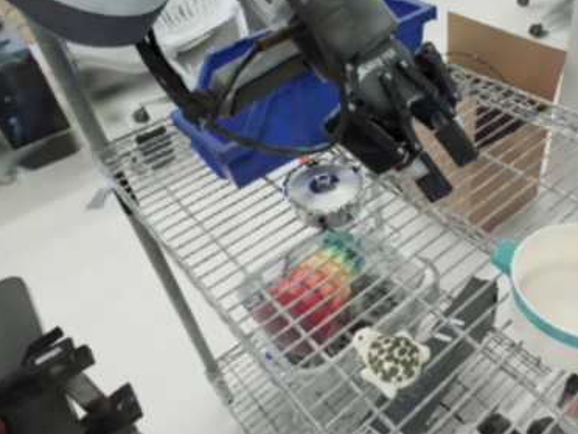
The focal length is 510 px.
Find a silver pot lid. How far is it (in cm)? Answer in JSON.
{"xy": [333, 190], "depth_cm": 58.4}
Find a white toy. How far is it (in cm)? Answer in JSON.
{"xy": [381, 353], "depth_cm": 42.3}
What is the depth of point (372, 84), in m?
0.38
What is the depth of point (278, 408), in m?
1.18
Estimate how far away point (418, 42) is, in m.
0.74
